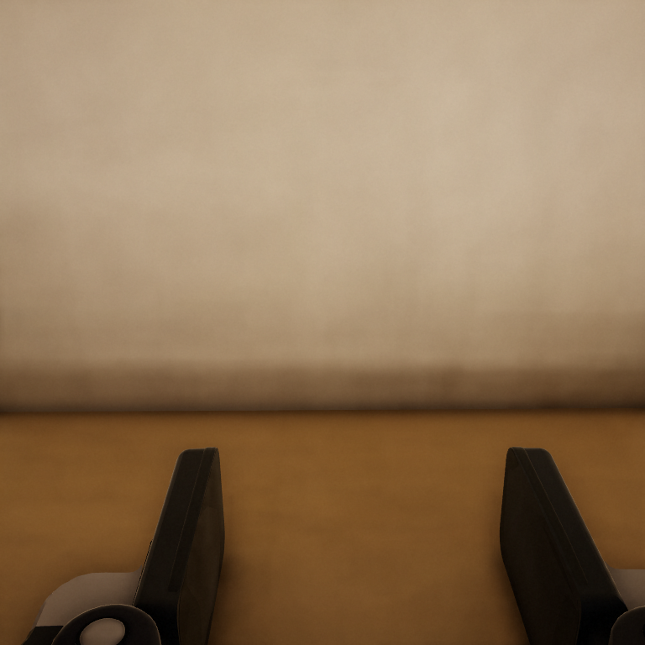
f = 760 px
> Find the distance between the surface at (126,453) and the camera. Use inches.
6.4 in
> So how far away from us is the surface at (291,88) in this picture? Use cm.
15.3 cm
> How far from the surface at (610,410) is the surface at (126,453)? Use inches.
4.4 in
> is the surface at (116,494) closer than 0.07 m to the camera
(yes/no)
no
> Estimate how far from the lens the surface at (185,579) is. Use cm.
9.7 cm
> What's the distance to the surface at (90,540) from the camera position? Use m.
0.137 m
